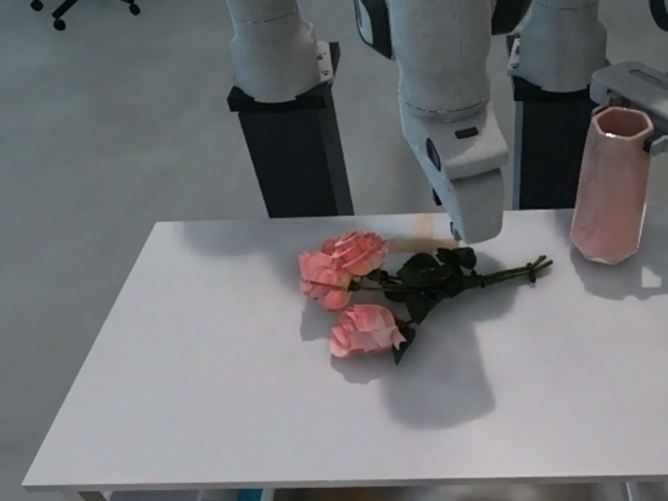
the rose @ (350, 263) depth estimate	28.8 inches
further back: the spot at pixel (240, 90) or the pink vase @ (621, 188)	the spot at pixel (240, 90)
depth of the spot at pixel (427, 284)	29.9 inches
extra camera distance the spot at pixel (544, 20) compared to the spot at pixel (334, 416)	10.5 inches
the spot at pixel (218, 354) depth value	31.1 inches
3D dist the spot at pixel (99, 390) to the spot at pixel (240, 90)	23.1 inches
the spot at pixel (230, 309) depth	33.1 inches
